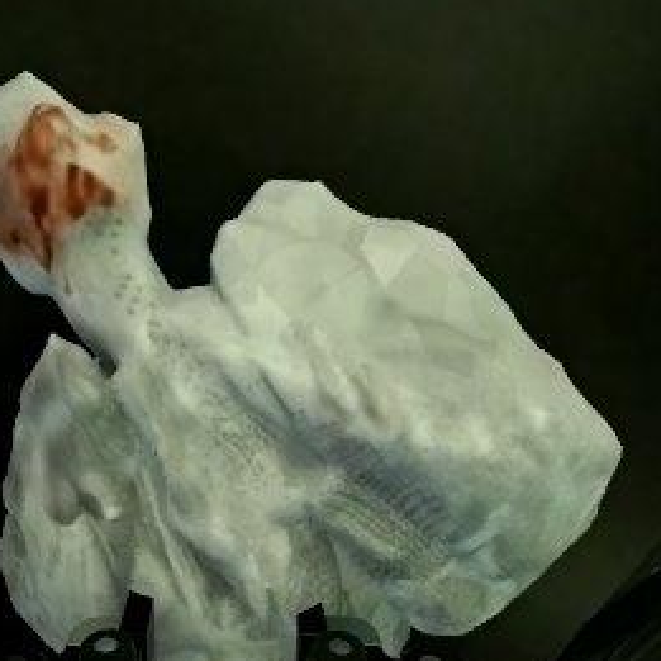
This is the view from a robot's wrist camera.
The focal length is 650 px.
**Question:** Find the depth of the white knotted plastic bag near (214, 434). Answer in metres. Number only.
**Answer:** 0.143

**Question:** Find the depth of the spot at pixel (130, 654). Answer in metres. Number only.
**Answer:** 0.122

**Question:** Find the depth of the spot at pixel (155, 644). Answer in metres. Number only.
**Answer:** 0.148

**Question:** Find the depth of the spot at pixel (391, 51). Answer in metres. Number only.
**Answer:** 0.243

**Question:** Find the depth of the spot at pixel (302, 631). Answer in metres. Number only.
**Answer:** 0.140

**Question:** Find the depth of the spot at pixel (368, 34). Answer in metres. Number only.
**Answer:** 0.242

